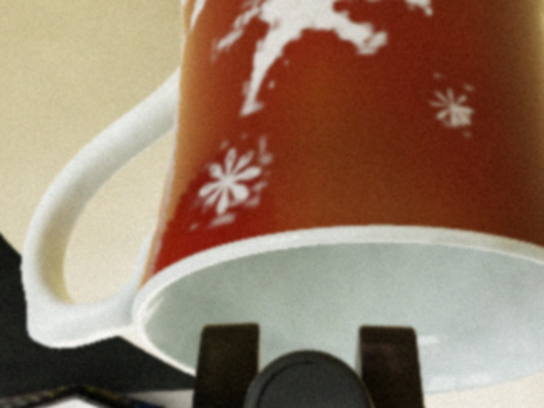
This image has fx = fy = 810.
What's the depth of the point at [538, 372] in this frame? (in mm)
I'd estimate 176 millimeters.

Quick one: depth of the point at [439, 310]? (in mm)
About 195 millimeters.

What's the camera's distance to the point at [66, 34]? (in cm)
Its depth is about 22.4 centimeters.

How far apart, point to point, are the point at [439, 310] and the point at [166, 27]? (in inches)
Looks like 4.1 inches.

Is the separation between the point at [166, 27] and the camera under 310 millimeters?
Yes.

